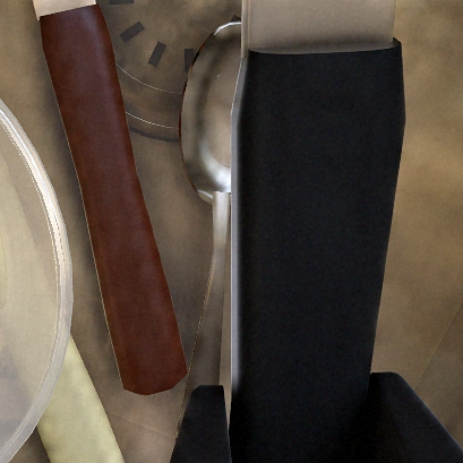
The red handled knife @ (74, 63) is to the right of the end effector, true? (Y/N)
N
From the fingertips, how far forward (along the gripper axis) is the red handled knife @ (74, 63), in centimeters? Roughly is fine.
12 centimeters
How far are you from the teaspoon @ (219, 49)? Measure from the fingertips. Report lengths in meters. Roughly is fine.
0.14 meters
